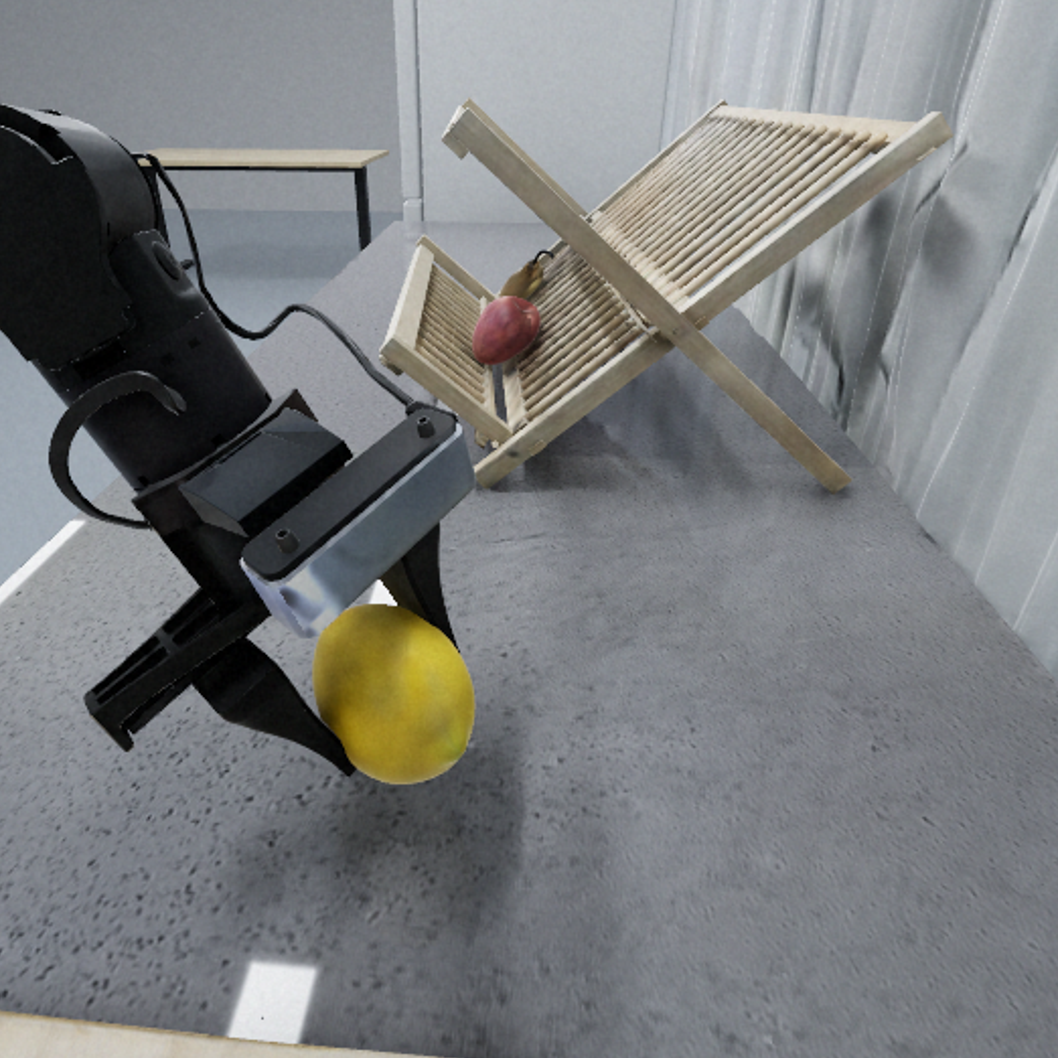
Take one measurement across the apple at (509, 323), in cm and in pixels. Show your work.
Physical size ≈ 7.5 cm
Endpoints: (475, 358), (530, 303)
Size in the image = √((530 − 475)² + (358 − 303)²) = 78 px
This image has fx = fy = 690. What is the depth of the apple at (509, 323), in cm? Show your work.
Depth = focal length × physical size / size in the image = 690 × 7.5 / 78 = 66.3 cm
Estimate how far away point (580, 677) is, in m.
0.375
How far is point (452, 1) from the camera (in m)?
1.438
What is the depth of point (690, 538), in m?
0.491
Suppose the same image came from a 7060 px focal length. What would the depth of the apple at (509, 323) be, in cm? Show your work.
Depth = focal length × physical size / size in the image = 7060 × 7.5 / 78 = 678.8 cm
